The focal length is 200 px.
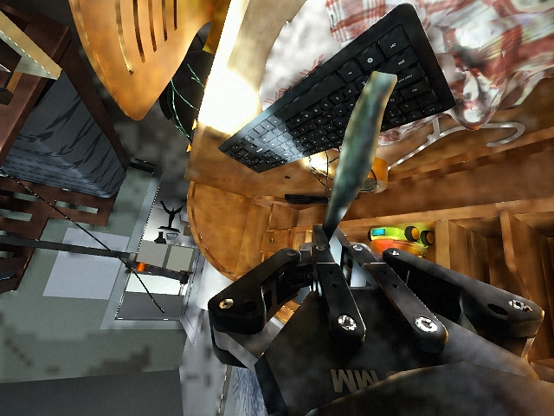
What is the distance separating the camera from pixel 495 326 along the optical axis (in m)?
0.073

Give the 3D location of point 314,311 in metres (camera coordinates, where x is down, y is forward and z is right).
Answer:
(0.041, 0.080, 0.015)

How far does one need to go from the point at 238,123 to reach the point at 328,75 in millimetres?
227

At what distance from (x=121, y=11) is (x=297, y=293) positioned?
1.279 ft

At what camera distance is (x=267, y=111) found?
0.337 metres

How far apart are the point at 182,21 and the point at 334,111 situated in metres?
0.382

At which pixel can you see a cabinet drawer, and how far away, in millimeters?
[282,239], 696 millimeters

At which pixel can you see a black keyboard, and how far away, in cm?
(318, 115), 30.7 cm

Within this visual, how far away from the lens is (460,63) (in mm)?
208

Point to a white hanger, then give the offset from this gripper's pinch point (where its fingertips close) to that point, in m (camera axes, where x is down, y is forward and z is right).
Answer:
[434,138], offset (-0.147, 0.191, 0.239)

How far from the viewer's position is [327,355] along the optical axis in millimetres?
62

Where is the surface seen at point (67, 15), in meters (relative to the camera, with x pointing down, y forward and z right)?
(-0.943, 0.994, -1.024)

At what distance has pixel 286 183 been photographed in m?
0.696

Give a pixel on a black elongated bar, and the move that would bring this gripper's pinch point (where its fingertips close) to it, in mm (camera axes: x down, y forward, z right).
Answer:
(289,200), offset (-52, 628, 10)

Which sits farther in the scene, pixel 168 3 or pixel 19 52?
pixel 19 52

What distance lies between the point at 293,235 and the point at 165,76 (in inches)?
20.95

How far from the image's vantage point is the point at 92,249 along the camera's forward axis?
0.639 meters

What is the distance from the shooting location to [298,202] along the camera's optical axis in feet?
2.569

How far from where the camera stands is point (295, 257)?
113mm

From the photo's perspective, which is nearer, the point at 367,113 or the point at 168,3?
the point at 367,113
